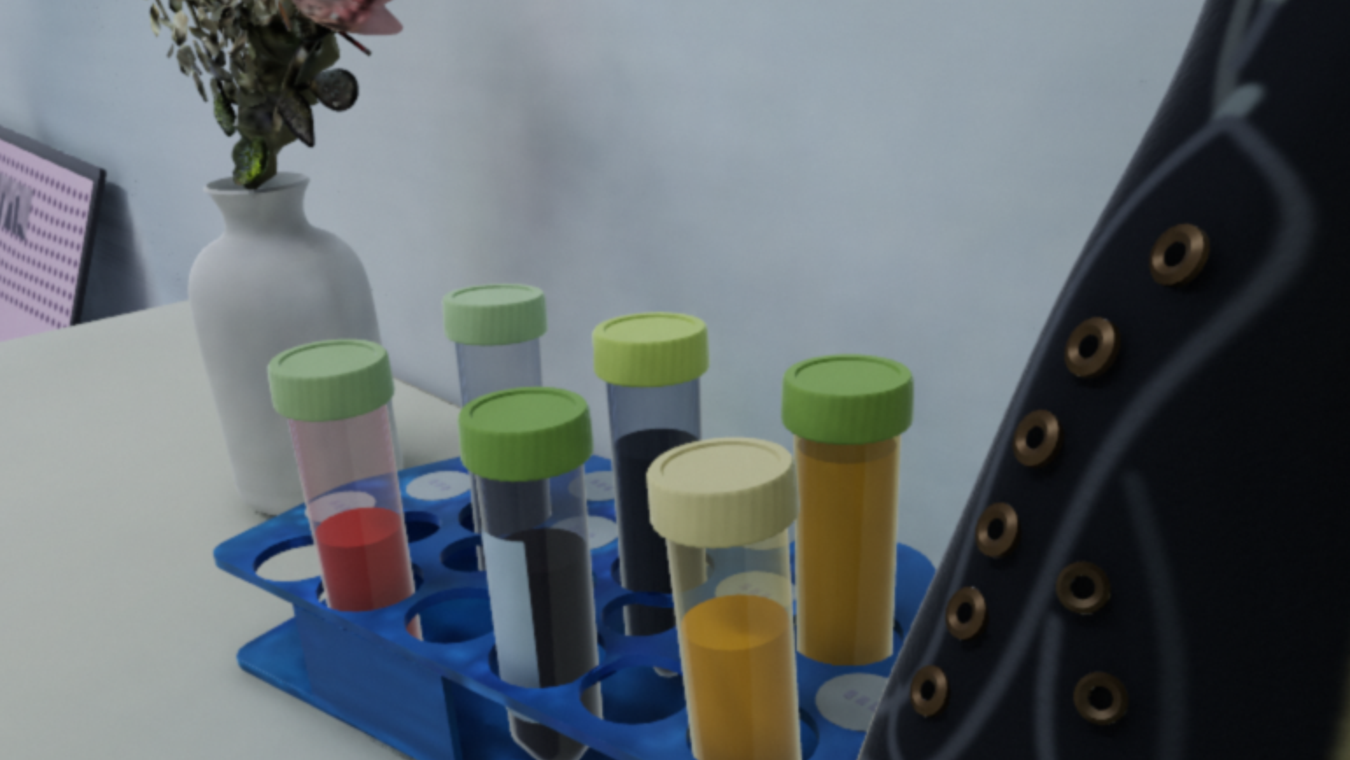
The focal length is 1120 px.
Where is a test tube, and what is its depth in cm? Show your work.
Location: (342, 487)
Edge pixels: (308, 518), (400, 504)
Size in the image = √((400 - 308)² + (518 - 504)²) = 93 px
Real size ≈ 2.7 cm
Depth = focal length · real size / size in the image = 1120 · 2.7 / 93 = 32.5 cm
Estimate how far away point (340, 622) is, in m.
0.338
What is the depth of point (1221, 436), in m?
0.172
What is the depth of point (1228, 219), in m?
0.173
